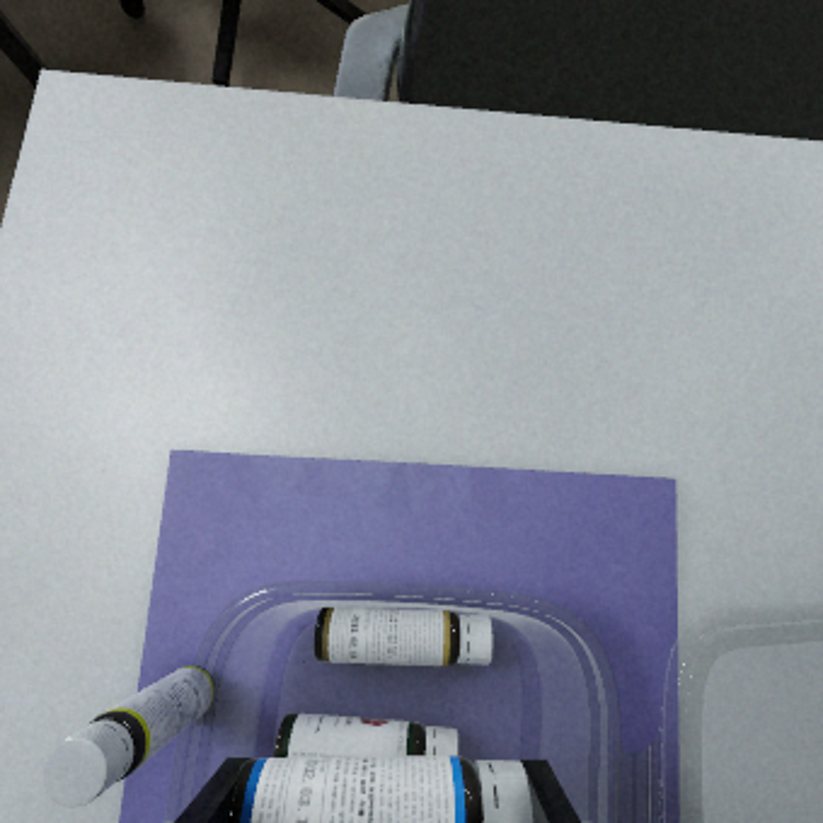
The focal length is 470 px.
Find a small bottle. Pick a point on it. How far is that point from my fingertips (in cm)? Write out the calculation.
Where the fingertips would meet: at (390, 777), depth ≈ 14.3 cm
Small bottle: at (357, 819), depth ≈ 11.7 cm
Forward = object depth − fingertip depth = 11.7 − 14.3 = -2.6 cm
Right of the fingertips ≈ -0.6 cm
Down from the fingertips ≈ -0.7 cm
Total distance = √(forward² + right² + down²) = √((-2.6)² + (-0.6)² + (-0.7)²) = 2.8 cm
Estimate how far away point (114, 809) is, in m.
0.224
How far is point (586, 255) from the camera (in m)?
0.260
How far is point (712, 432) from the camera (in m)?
0.246
